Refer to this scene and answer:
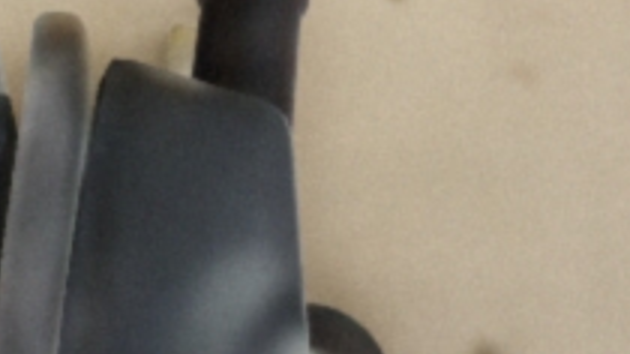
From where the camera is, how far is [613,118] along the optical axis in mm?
198

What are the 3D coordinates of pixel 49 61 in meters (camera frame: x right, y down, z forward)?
(-0.031, -0.014, 0.139)

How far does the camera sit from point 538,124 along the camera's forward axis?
7.72 inches

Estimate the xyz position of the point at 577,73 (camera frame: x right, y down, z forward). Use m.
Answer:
(0.044, -0.018, 0.202)

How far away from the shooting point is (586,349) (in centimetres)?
17.7

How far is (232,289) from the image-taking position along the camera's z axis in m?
0.133

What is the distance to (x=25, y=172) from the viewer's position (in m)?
0.131

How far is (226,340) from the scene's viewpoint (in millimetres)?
130

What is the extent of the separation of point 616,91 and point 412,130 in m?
0.036

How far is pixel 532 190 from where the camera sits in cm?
19.0

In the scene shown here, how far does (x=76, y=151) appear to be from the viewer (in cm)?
13.8

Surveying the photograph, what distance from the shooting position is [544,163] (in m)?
0.192

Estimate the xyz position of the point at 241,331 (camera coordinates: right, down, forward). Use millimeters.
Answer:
(-8, 17, 131)
